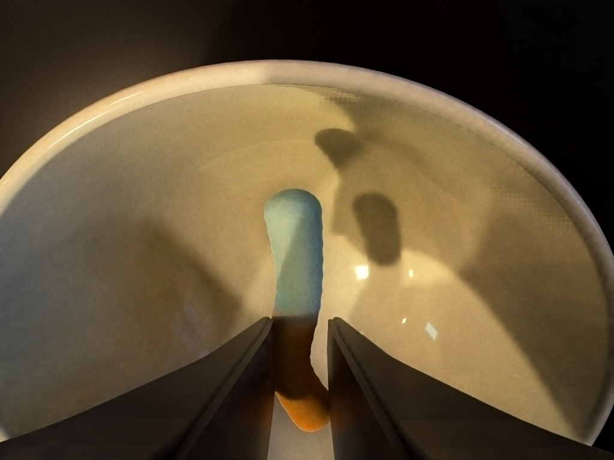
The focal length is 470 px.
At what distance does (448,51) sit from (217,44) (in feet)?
0.188

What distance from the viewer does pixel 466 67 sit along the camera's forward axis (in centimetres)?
11.8

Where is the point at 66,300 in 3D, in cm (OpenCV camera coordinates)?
(-5.1, 1.5, 10.0)

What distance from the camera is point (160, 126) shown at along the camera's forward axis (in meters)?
0.082

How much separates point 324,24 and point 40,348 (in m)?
0.096

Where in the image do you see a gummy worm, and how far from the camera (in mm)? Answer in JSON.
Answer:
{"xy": [298, 214], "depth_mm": 89}

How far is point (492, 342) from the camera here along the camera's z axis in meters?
0.109

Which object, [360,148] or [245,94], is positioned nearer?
[245,94]

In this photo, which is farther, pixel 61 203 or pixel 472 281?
pixel 472 281

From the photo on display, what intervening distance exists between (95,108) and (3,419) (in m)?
0.065

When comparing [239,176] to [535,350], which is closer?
[535,350]

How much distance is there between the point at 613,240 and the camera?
0.458ft

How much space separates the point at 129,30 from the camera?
11.6cm

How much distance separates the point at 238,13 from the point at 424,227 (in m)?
0.070

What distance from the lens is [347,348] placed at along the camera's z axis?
0.071 m

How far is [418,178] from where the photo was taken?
4.33 inches

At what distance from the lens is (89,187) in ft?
0.285

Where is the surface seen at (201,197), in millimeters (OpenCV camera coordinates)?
(-27, -8, 122)
